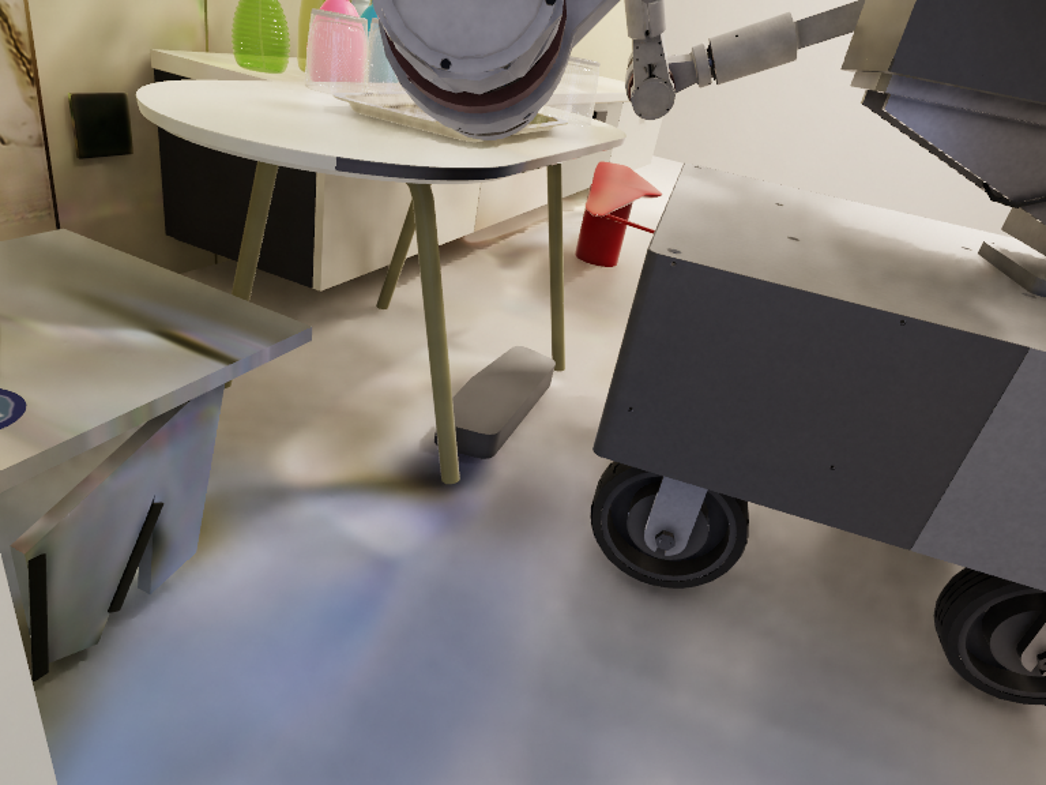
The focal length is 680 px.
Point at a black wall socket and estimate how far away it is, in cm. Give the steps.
Location: (104, 132)
Endpoints: (72, 126), (130, 121)
Apparent span = √((130 - 72)² + (126 - 121)²) = 58 px
Physical span ≈ 9.1 cm
Depth = focal length × physical span / apparent span = 680 × 9.1 / 58 = 106.7 cm
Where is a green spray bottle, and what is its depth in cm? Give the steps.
Location: (264, 38)
Endpoints: (231, 36), (288, 36)
Apparent span = 288 - 231 = 57 px
Physical span ≈ 8.4 cm
Depth = focal length × physical span / apparent span = 680 × 8.4 / 57 = 100.2 cm
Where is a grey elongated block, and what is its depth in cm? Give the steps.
Location: (516, 371)
Endpoints: (471, 378), (522, 419)
Apparent span = √((522 - 471)² + (419 - 378)²) = 65 px
Physical span ≈ 10.2 cm
Depth = focal length × physical span / apparent span = 680 × 10.2 / 65 = 106.7 cm
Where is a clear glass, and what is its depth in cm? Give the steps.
Location: (347, 48)
Endpoints: (307, 50), (367, 54)
Apparent span = √((367 - 307)² + (54 - 50)²) = 60 px
Physical span ≈ 7.4 cm
Depth = focal length × physical span / apparent span = 680 × 7.4 / 60 = 83.9 cm
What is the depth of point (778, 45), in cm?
95.9
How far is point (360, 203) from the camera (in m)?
1.138
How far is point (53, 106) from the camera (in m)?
0.969
